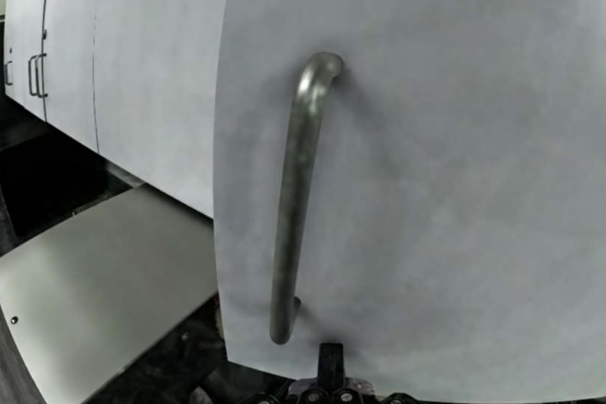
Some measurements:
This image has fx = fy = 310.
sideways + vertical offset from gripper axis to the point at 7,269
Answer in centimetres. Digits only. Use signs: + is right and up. -32.7, 1.8
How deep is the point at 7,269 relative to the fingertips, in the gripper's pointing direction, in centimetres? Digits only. 2.9
